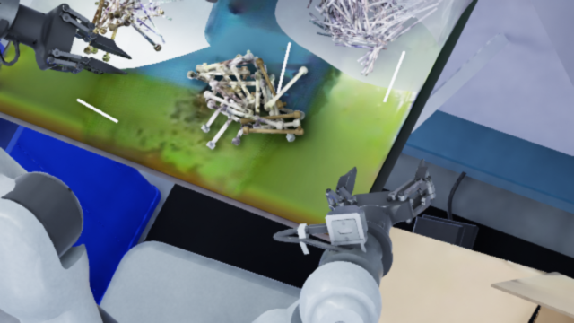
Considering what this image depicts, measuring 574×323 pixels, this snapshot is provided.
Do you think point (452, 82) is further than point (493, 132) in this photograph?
No

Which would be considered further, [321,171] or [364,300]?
[321,171]

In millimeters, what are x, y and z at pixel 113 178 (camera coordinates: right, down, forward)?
(-307, 31, 3809)

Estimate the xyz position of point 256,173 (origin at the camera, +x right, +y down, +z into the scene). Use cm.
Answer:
(-4.2, 1.7, 294.2)

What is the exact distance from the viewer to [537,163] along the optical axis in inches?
144.46

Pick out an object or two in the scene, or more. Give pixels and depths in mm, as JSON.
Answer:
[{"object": "brown knobbed rod", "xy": [287, 131], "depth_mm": 2930}]

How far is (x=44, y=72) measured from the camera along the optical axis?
3130 millimetres

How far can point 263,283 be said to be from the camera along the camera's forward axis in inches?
138.49

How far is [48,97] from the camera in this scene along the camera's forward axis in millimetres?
3109

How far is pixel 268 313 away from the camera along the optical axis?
98.73 inches

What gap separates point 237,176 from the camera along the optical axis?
2.95 m

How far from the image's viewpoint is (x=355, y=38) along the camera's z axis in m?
2.96

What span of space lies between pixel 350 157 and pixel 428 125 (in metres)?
0.88

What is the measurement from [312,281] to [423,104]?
55.3cm

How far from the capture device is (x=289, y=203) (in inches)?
114.39

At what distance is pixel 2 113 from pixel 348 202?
70.8 centimetres

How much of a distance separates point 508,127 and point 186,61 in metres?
0.82

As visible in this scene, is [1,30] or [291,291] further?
[291,291]
